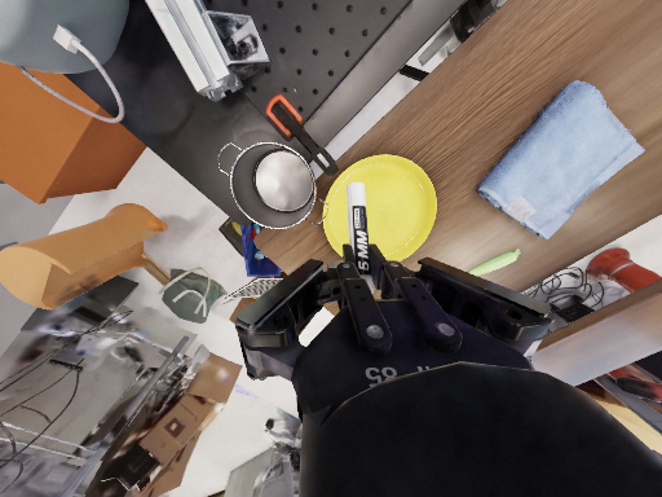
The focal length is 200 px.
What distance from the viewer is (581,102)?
26.6cm

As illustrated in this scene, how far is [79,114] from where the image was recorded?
60.0 centimetres

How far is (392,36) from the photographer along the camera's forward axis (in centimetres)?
23.0

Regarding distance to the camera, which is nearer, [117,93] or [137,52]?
[117,93]

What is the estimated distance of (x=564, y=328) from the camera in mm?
305

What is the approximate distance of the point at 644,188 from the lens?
1.123 feet

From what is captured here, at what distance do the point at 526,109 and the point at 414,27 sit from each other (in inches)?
8.04

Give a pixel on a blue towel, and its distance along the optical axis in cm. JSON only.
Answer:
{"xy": [573, 148], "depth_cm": 29.0}

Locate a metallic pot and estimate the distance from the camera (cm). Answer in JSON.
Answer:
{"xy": [283, 188], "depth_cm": 29.3}

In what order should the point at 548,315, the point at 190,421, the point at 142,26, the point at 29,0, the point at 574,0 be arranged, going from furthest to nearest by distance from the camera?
the point at 190,421, the point at 574,0, the point at 142,26, the point at 29,0, the point at 548,315

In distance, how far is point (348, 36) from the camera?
22.0 centimetres

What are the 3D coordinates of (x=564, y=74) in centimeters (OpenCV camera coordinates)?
(31.9, -23.7, 27.5)

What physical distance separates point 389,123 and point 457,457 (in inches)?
13.55

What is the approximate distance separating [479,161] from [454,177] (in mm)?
41

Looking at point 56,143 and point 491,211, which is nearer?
point 491,211

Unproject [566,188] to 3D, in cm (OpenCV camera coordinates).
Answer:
(36.8, -9.4, 31.4)

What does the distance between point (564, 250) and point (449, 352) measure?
1.689ft

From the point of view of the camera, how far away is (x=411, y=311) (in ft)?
0.288

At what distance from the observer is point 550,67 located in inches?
10.71
